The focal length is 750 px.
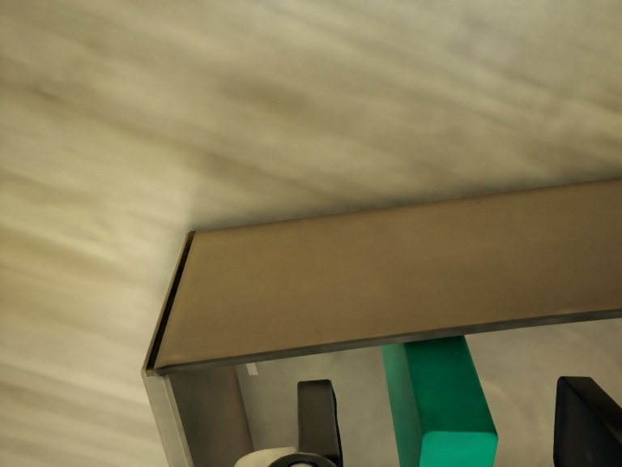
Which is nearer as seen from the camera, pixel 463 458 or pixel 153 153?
pixel 463 458

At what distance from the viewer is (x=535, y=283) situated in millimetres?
176

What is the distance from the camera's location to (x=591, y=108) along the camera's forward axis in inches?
8.44

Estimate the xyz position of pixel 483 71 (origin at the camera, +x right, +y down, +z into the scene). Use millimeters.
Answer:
(48, -45, 209)

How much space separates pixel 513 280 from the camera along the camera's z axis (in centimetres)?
17.8

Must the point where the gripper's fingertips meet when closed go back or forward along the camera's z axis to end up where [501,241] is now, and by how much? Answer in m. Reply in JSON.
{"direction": "forward", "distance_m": 0.029}

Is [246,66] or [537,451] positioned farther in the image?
[537,451]

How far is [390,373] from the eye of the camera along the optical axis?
19.6 cm

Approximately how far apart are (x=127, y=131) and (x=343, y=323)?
9.0 cm

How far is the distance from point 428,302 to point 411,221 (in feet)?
0.145

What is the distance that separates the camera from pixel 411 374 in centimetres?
16.5

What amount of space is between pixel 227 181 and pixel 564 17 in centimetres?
10.5

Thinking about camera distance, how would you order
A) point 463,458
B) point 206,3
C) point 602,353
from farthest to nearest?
point 602,353
point 206,3
point 463,458

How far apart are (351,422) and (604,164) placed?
11.9cm

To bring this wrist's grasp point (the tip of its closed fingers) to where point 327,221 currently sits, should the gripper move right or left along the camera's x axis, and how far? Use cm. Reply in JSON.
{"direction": "left", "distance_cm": 2.4}

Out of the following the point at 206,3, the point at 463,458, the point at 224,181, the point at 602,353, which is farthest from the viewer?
the point at 602,353

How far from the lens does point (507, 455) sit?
0.883 feet

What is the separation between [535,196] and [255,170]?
0.270 feet

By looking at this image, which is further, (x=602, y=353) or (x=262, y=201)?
(x=602, y=353)

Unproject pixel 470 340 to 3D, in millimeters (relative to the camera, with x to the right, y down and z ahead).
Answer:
(52, 35, 246)

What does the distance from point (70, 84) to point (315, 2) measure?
0.072 m

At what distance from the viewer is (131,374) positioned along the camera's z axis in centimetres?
25.6

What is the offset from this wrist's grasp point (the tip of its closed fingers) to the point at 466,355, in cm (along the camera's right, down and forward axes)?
(0.6, -1.2, 0.3)

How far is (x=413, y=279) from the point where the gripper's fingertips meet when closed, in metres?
0.034

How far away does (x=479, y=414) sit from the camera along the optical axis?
152 mm

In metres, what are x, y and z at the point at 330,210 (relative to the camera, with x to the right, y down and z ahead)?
(0.006, -0.007, 0.228)

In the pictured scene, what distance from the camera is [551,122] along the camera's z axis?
0.216 m
